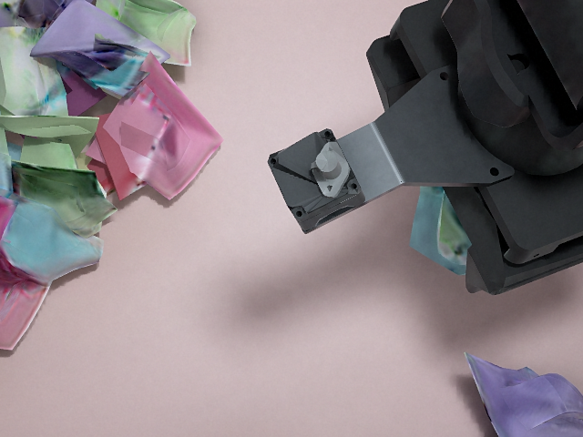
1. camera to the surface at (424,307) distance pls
980mm
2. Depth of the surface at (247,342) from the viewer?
975mm
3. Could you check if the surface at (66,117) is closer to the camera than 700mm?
No
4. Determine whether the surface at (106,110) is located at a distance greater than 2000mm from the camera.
No
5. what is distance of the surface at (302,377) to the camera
965mm
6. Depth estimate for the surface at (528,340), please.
969mm
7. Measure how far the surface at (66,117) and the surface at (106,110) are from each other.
74mm
